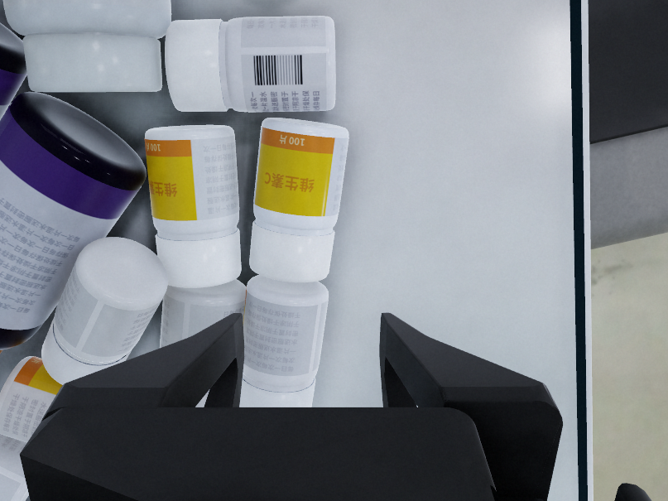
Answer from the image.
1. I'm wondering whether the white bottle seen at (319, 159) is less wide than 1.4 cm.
no
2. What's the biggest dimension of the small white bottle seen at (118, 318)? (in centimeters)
4.5 cm
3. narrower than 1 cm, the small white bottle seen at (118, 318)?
no
